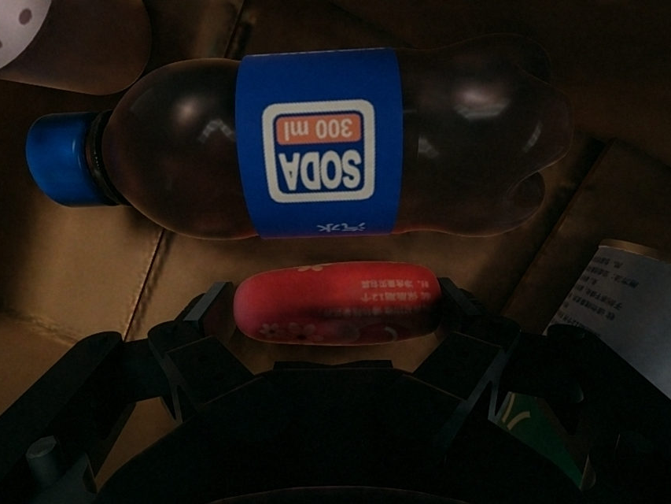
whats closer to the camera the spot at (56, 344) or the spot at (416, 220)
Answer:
the spot at (416, 220)
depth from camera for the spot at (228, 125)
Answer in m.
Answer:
0.087 meters
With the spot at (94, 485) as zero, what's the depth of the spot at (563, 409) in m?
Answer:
0.029 meters
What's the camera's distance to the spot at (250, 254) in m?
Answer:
0.156 meters
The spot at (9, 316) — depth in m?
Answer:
0.157 meters
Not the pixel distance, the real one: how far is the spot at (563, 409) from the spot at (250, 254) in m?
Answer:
0.126 meters
